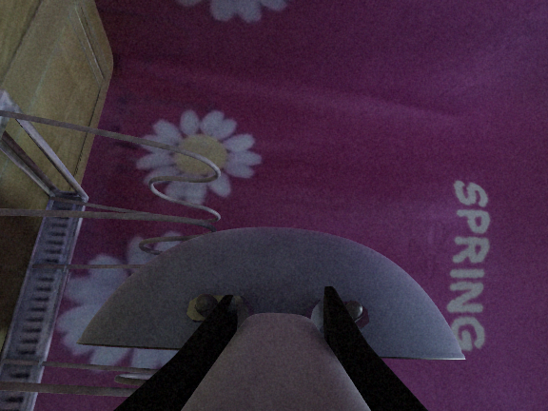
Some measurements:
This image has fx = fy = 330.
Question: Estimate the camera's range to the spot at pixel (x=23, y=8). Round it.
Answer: Maybe 0.34 m.

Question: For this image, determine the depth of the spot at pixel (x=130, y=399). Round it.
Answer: It's 0.07 m away.

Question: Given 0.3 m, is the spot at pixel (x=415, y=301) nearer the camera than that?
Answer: yes

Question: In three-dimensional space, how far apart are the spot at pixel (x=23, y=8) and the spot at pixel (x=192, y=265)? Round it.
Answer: Approximately 0.33 m.

